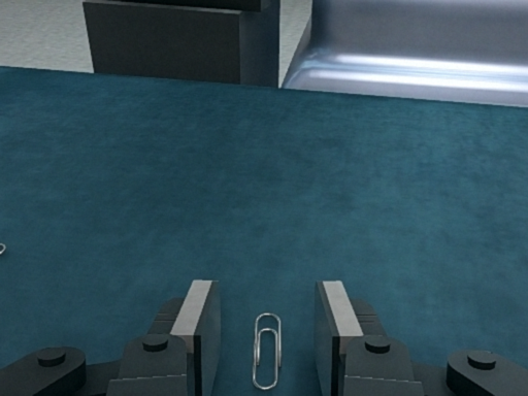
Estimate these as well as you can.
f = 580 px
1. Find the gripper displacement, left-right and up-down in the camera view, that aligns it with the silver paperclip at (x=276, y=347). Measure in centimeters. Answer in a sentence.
You'd go 0.3 centimetres right and 1.1 centimetres down.
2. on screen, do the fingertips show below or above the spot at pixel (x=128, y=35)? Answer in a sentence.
The fingertips appear below the spot at pixel (x=128, y=35) in the photo.
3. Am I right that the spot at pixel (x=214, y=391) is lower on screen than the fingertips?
Yes.
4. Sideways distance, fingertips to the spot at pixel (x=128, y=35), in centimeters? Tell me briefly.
Around 12.2 centimetres left.
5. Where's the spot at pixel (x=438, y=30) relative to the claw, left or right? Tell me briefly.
Right, no doubt.
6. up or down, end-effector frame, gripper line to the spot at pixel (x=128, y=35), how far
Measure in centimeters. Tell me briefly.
About 9.9 centimetres up.
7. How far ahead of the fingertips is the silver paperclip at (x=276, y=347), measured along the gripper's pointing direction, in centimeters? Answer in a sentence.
The silver paperclip at (x=276, y=347) is 1.0 centimetres ahead.
